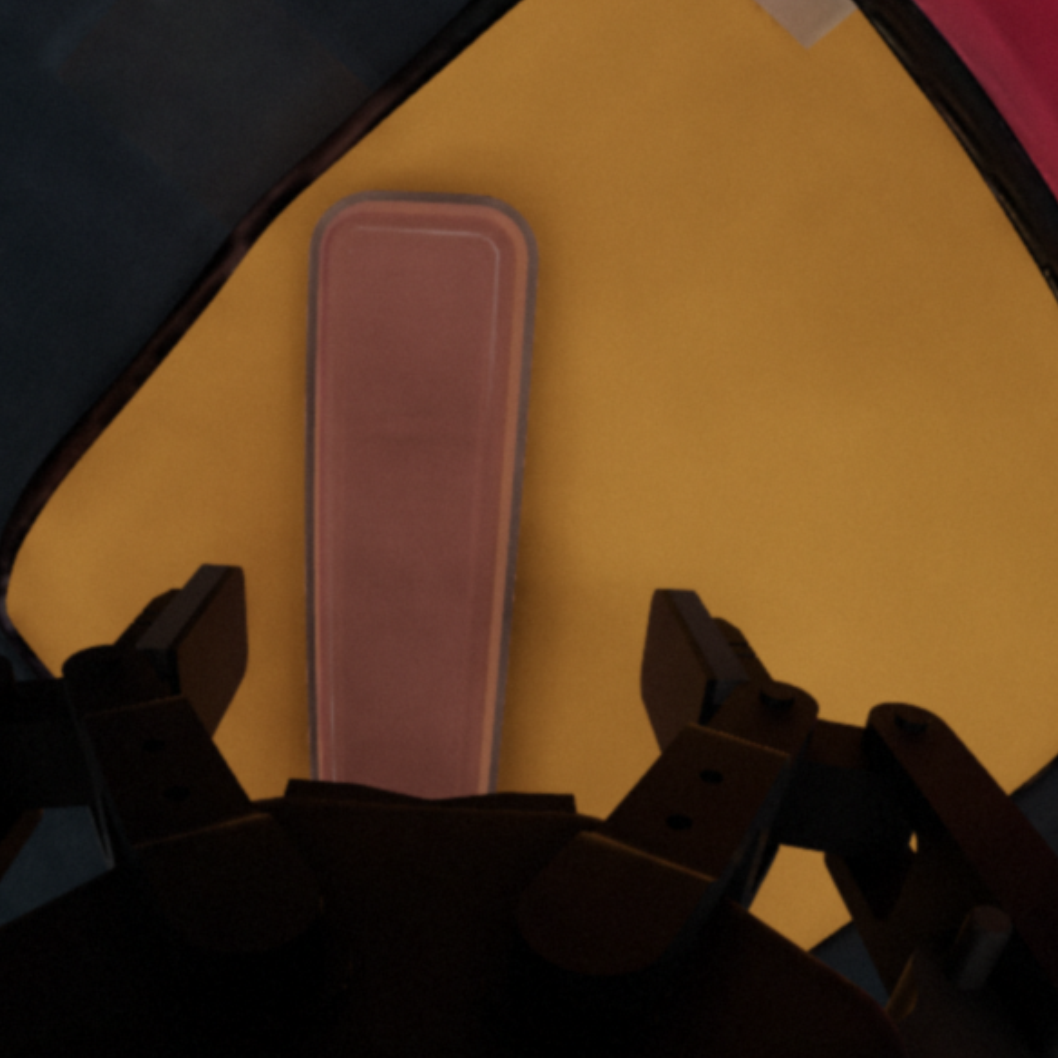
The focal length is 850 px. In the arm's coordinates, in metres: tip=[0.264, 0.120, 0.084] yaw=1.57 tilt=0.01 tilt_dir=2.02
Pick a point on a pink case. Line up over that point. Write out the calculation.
Pink case: pixel (426, 406)
Going straight down, the gripper lands at: (449, 557)
Gap right in the image ≈ -0.006 m
Gap up in the image ≈ 0.034 m
Image right, in the arm's axes = (cos(yaw), sin(yaw)) = (cos(1.57), sin(1.57)) = (0.001, 1.000)
Image up, in the arm's axes = (-sin(yaw), cos(yaw)) = (-1.000, 0.001)
Move = gap right · image right + gap up · image up = -0.006 · (0.001, 1.000) + 0.034 · (-1.000, 0.001) = (-0.034, -0.006) m
Target = tip + move = (0.264, 0.120) + (-0.034, -0.006) = (0.230, 0.114) m
Distance to move = √((-0.034)² + (-0.006)²) = 0.035 m
Lined up before the move (within 0.02 m)? 0.035 ≥ 0.02, so no
